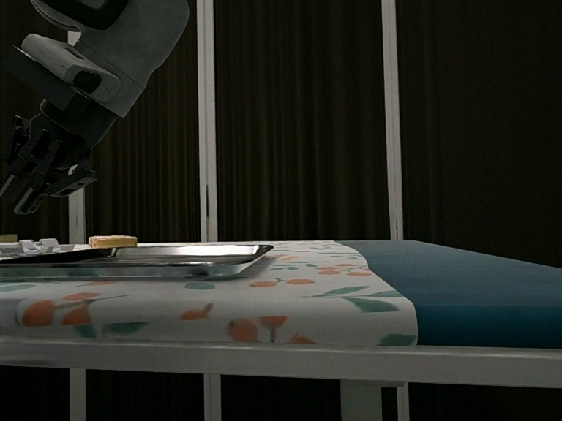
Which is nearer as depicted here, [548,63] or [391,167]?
[548,63]

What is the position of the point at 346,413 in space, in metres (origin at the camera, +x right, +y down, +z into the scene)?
(0.084, 0.261, 0.436)

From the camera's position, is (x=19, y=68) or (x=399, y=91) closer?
(x=19, y=68)

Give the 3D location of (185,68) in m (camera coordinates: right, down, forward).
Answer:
(-0.292, -0.435, 1.036)

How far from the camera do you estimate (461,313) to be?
0.185 meters

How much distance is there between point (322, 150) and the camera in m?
1.046

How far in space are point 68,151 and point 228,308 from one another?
1.137 feet

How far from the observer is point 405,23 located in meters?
1.045

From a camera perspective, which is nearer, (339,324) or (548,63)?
(339,324)

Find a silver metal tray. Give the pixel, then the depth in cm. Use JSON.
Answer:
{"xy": [231, 254], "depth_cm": 46.9}

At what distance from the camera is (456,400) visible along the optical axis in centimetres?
93.2

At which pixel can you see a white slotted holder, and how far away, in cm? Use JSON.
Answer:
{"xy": [28, 247], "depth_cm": 54.6}

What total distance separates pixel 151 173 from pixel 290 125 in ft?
1.539

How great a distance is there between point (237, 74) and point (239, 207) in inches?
15.65

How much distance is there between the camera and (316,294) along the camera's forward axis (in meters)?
0.218

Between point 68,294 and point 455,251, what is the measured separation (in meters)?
0.467

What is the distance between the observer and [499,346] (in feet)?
0.598

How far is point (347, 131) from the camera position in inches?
41.72

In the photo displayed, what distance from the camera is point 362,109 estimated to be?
107.0 cm
